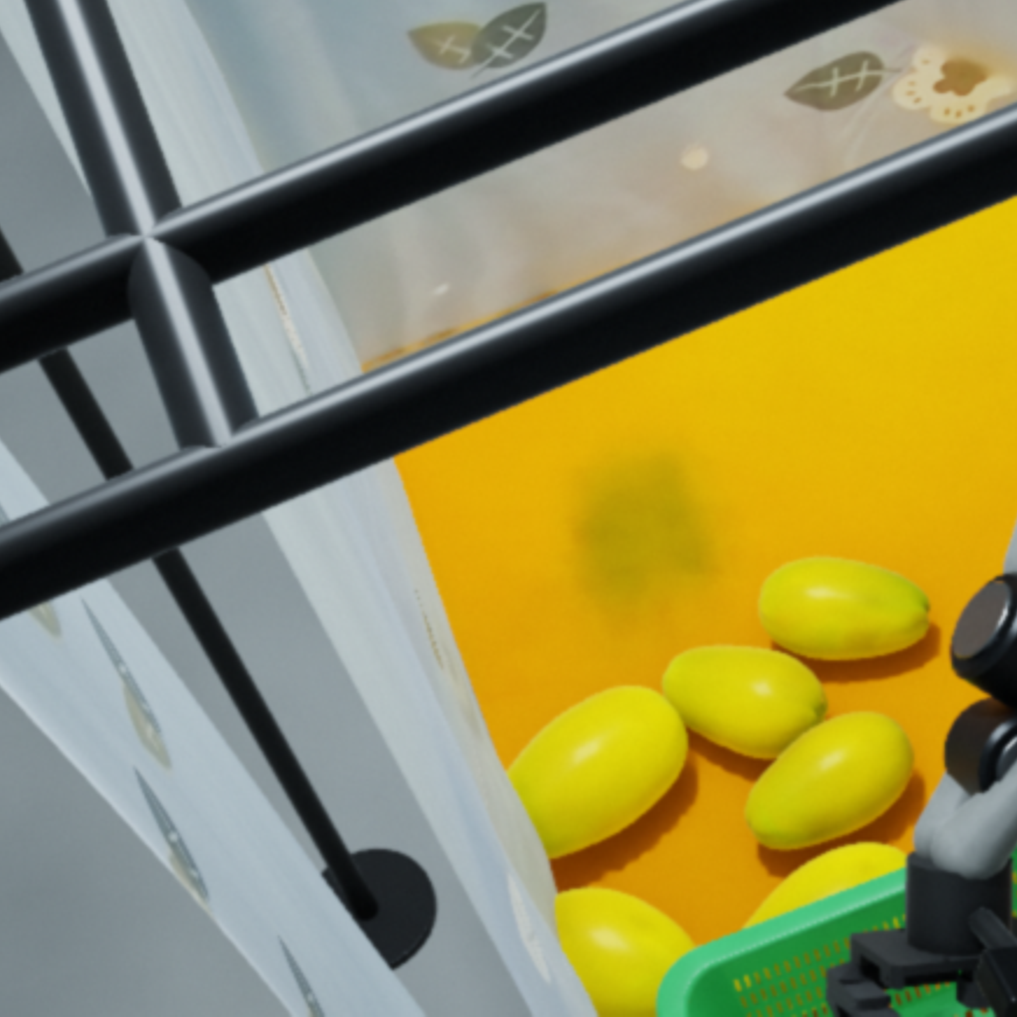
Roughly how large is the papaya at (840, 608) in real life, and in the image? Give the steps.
Real span ≈ 10.6 cm
Edges: (758, 608), (930, 608)
Apparent span = 930 - 758 = 172 px
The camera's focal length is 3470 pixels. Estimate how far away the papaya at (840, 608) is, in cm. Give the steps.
Depth = focal length × real span / apparent span = 3470 × 10.6 / 172 = 213.8 cm
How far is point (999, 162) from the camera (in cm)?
78.3
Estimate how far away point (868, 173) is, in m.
0.785
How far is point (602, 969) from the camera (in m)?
1.995
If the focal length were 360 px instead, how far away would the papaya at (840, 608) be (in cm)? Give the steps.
Depth = focal length × real span / apparent span = 360 × 10.6 / 172 = 22.2 cm
